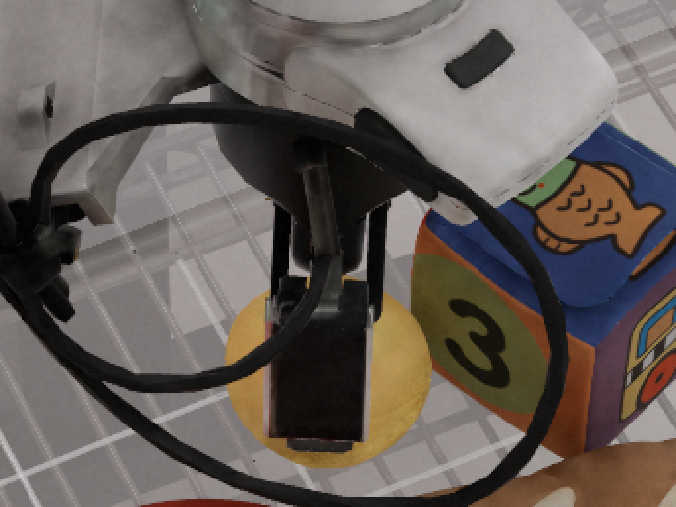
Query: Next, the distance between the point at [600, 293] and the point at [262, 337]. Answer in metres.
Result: 0.11 m.
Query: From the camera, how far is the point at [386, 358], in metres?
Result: 1.37 m.
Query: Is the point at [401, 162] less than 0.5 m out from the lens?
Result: No.
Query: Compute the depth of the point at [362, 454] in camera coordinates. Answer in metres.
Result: 1.38 m.
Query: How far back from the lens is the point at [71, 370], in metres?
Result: 1.22 m.
